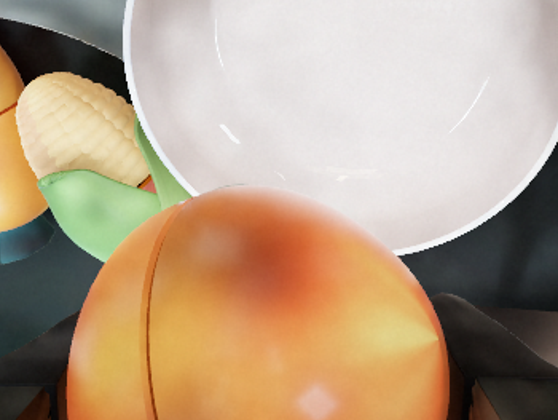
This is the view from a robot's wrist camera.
The distance between the camera and the orange fruit at pixel (276, 358) comes out to 4.0 inches.
From the camera's viewpoint, the farther of the frying pan at pixel (407, 79) and point (326, 323) is the frying pan at pixel (407, 79).
Comparing point (150, 241) and point (78, 152), the more distant object is point (78, 152).
Point (262, 374) has a depth from the camera of 4.0 inches.
The distance from the camera to point (27, 194) is 9.9 inches.
From where the picture was taken, point (314, 59) is about 9.5 inches away.
Straight-line distance, the frying pan at pixel (407, 79) to the orange fruit at pixel (276, 358): 6.0 inches.
